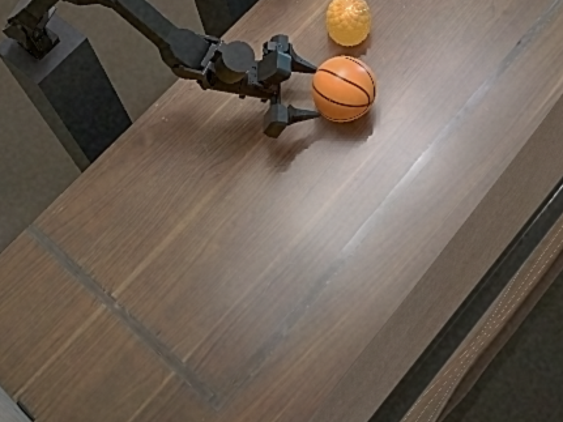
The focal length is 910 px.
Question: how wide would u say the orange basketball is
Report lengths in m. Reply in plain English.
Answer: roughly 0.11 m

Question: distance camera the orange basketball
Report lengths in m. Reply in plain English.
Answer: It's 1.58 m away.

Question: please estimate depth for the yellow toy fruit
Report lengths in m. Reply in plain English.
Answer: Approximately 1.68 m.

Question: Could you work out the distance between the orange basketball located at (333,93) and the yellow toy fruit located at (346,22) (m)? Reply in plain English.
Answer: It's about 0.16 m.

